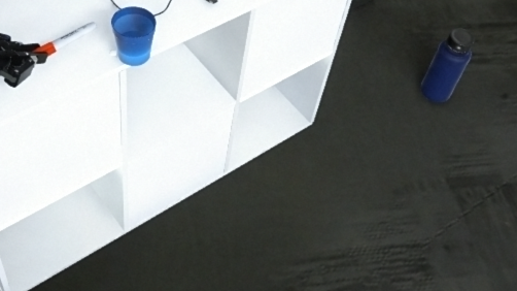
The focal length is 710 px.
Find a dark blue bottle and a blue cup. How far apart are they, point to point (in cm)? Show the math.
Dark blue bottle: at (451, 54), depth: about 195.3 cm
Blue cup: at (134, 32), depth: about 126.5 cm
Gap across the image: about 77.2 cm
Depth gap = 195.3 - 126.5 = 68.8 cm
Total distance = sqrt(gap across the image^2 + depth gap^2) = sqrt(77.2^2 + 68.8^2) = 103.4 cm
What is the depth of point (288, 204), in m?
1.810
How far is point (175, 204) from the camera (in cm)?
177.4
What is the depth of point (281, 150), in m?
1.919
